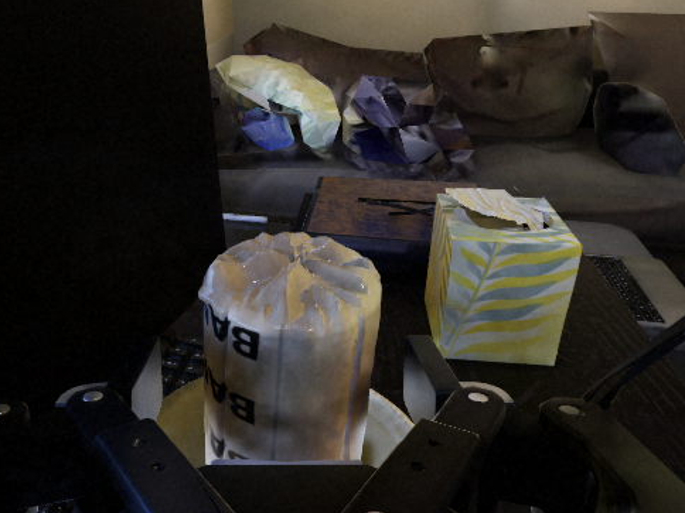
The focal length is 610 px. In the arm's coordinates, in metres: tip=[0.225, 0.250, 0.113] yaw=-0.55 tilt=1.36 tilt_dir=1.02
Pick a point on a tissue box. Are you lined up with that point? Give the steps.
Tissue box: at (503, 297)
Where the gripper would land if lowered vertically: (283, 447)
Error right in the picture ≈ 0.205 m
Error up in the picture ≈ 0.322 m
Picture right, in the arm's axes = (cos(yaw), sin(yaw)) = (cos(-0.55), sin(-0.55)) = (0.853, -0.523)
Picture up, in the arm's axes = (-sin(yaw), cos(yaw)) = (0.523, 0.853)
Move = error right × picture right + error up × picture up = 0.205 × (0.853, -0.523) + 0.322 × (0.523, 0.853) = (0.343, 0.167) m
Goal = tip + move = (0.225, 0.250) + (0.343, 0.167) = (0.568, 0.417) m
Distance to move = √(0.343² + 0.167²) = 0.381 m
Lined up (within 0.02 m)? 0.381 ≥ 0.02, so no
